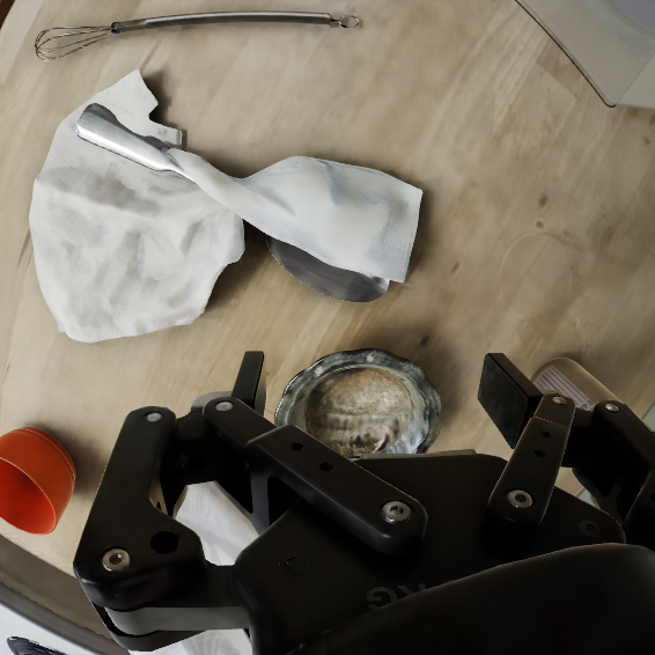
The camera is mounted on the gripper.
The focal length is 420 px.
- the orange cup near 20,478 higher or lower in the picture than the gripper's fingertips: lower
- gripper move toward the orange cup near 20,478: left: 0.255 meters, then down: 0.134 meters, then forward: 0.053 meters
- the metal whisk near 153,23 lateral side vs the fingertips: left
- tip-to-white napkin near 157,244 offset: left: 0.106 meters, then up: 0.040 meters, then forward: 0.059 meters
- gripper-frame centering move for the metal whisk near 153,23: left: 0.103 meters, then up: 0.158 meters
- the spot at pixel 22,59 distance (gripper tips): 0.259 meters
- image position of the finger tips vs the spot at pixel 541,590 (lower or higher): higher
